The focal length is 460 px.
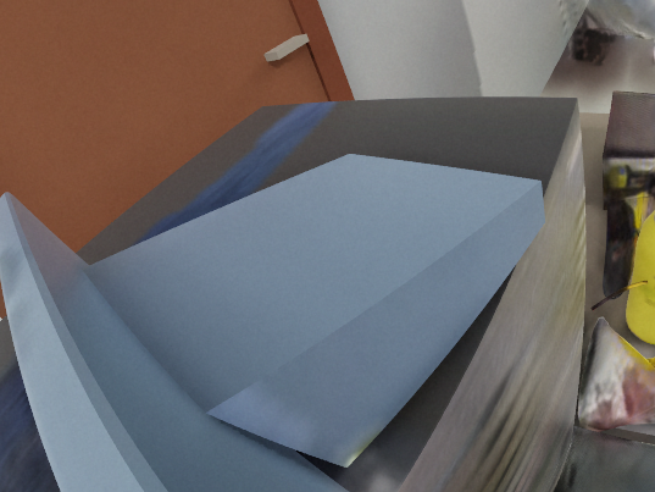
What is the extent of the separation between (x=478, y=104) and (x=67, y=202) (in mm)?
730

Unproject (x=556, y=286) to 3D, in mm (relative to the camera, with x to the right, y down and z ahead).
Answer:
(94, 18, 173)

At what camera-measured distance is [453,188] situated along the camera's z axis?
126 millimetres

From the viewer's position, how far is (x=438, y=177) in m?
0.135

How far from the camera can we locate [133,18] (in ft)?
2.400

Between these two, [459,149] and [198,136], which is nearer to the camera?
[459,149]

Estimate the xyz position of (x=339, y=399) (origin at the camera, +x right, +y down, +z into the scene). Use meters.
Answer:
(0.002, 0.029, 0.085)

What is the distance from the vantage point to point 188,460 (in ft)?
0.117

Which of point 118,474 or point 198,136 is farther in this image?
point 198,136

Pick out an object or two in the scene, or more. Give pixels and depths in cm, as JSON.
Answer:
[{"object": "dark brown box", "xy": [629, 111], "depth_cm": 66.4}]

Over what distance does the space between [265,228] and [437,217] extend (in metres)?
0.045

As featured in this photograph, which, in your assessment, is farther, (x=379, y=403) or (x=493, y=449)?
(x=493, y=449)

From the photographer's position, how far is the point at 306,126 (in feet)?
0.850

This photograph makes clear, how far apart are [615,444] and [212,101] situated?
2.939ft

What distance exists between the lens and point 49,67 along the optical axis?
2.096 feet

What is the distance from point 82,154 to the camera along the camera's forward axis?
2.358ft

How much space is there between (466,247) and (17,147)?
771 millimetres

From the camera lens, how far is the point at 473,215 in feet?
0.355
